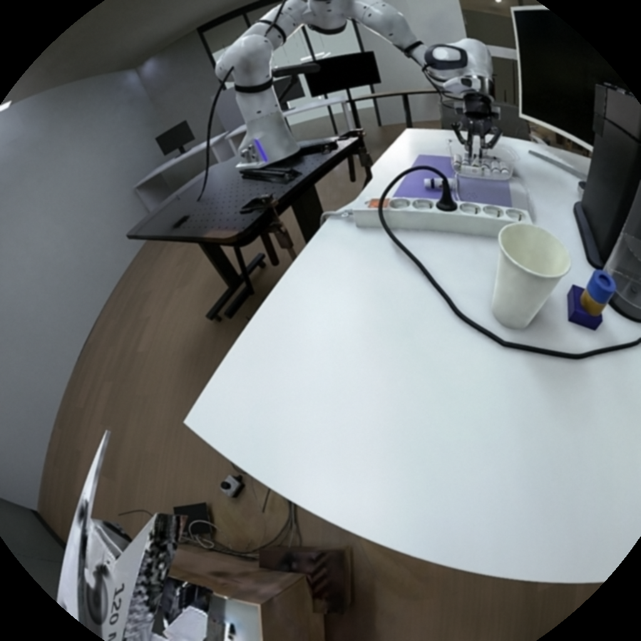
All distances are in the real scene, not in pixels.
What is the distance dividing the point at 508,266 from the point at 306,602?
0.904 meters

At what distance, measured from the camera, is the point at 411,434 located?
24.4cm

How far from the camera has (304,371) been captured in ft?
1.065

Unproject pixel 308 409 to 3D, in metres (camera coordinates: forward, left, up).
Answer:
(0.292, 0.013, -0.102)

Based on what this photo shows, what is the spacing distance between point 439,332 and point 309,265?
0.243 metres

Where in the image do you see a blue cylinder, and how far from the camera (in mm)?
(604, 285), 186 mm

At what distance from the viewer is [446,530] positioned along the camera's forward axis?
0.174 m

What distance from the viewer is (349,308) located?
36.6 cm

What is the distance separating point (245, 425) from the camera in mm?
299

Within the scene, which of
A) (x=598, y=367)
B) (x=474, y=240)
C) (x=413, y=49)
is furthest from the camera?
(x=413, y=49)

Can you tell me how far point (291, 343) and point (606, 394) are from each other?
428 millimetres

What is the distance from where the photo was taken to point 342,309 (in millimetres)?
368

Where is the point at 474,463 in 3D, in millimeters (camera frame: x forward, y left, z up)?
(205, -151, -140)

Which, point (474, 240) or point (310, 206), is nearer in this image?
point (474, 240)

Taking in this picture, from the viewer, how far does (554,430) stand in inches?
7.40

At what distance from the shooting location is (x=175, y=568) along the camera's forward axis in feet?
1.321

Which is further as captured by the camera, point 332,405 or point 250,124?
point 250,124

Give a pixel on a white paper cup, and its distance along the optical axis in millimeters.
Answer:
(522,280), 208 millimeters

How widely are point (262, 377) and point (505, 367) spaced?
300mm
